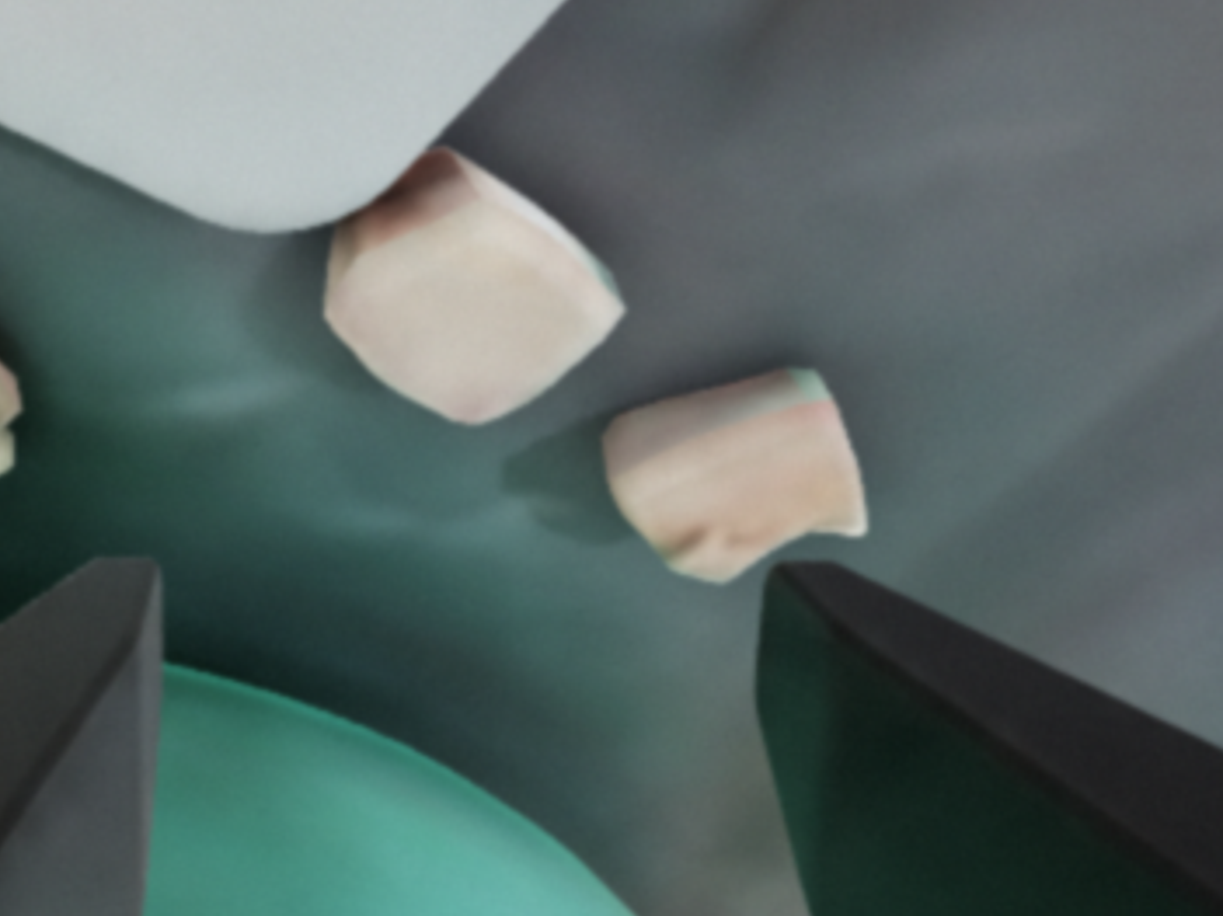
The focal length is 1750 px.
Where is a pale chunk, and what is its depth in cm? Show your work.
Position in the image: (486, 273)
Opposite edges: (373, 375), (539, 209)
Size in the image = √((539 − 373)² + (375 − 209)²) = 235 px
True size ≈ 2.2 cm
Distance = focal length × true size ÷ size in the image = 1750 × 2.2 ÷ 235 = 16.4 cm
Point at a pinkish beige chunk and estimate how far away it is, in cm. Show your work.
Position in the image: (733, 458)
Opposite edges: (624, 514), (846, 440)
Size in the image = √((846 − 624)² + (514 − 440)²) = 234 px
True size ≈ 2.4 cm
Distance = focal length × true size ÷ size in the image = 1750 × 2.4 ÷ 234 = 17.9 cm
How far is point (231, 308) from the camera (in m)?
0.173
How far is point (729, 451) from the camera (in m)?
0.176
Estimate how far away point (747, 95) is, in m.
0.159
